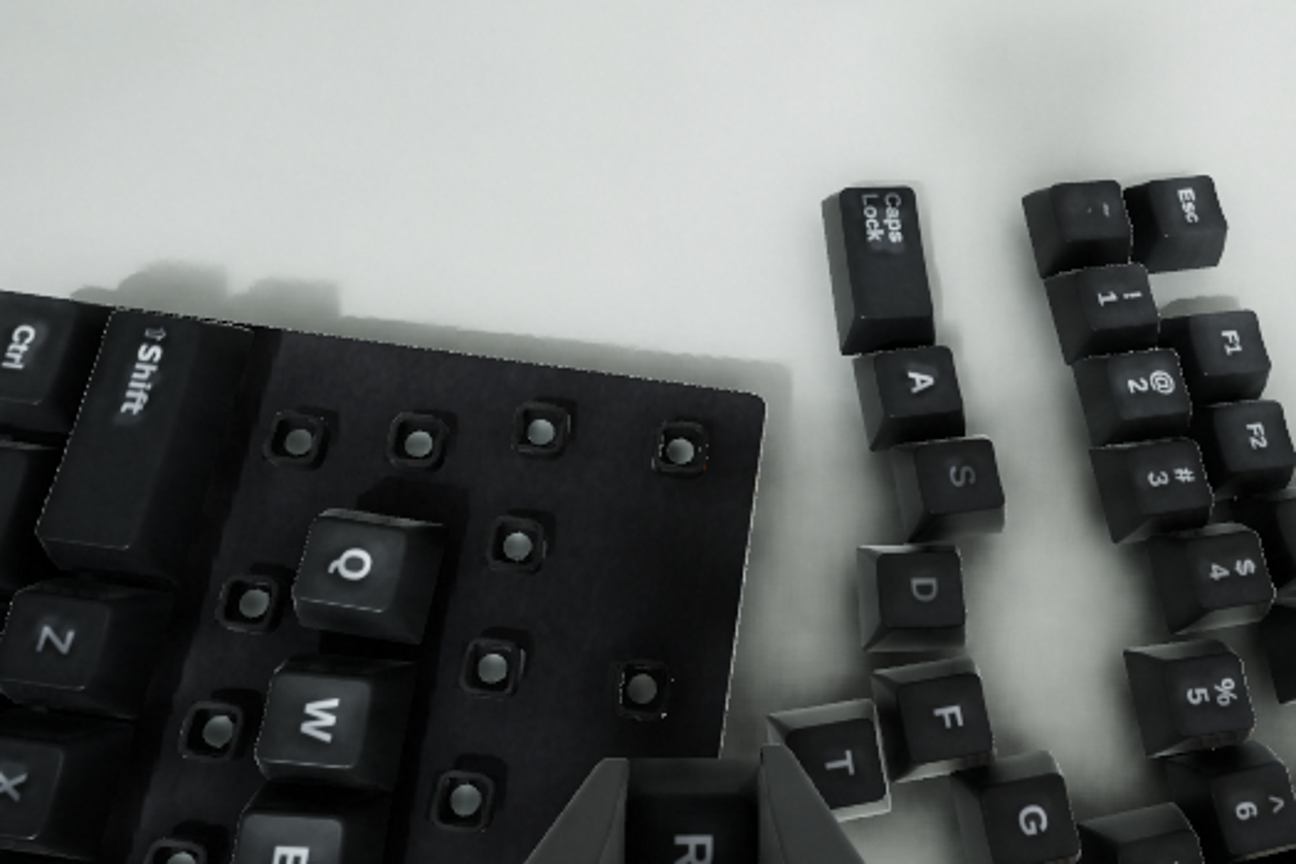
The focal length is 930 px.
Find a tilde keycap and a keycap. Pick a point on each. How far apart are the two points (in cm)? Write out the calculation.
Tilde keycap: at (1094, 216), depth ≈ 17.5 cm
Keycap: at (1255, 803), depth ≈ 15.0 cm
Offset in the image plane ≈ 10.4 cm
Depth offset = 17.5 - 15.0 = 2.5 cm
Straight-line distance = √(offset in the image plane² + depth offset²) = √(10.4² + 2.5²) = 10.7 cm
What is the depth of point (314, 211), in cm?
17.3
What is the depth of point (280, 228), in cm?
17.2
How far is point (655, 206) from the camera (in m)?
0.181
